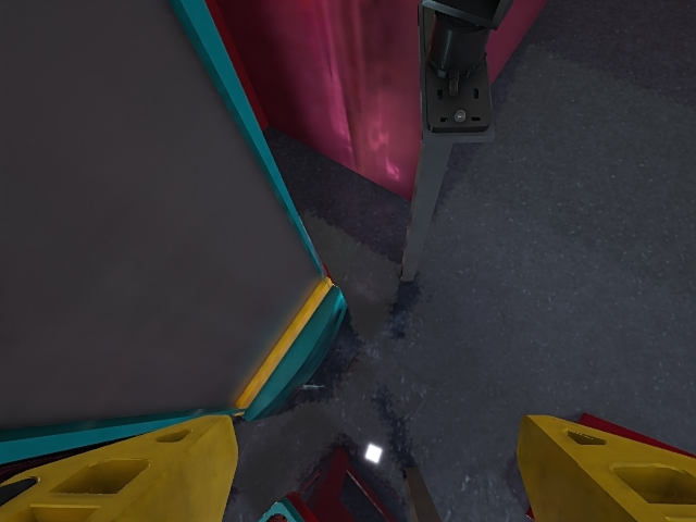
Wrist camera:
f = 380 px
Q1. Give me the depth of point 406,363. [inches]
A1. roughly 49.3 in

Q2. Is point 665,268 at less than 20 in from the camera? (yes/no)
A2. no

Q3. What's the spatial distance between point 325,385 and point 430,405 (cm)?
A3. roughly 33.8 cm

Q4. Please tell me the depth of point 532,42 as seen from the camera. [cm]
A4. roughly 162.2 cm

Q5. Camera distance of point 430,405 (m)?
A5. roughly 1.205 m

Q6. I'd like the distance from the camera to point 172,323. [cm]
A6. roughly 52.9 cm

